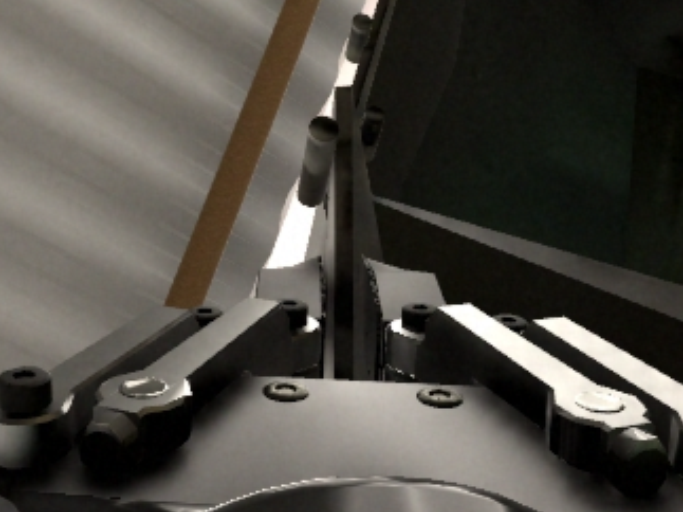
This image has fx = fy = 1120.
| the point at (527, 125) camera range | 63 cm. |
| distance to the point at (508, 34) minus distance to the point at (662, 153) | -14 cm. |
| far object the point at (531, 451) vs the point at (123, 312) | The point at (123, 312). |
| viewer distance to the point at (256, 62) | 194 cm. |
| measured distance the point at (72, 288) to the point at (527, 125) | 122 cm. |
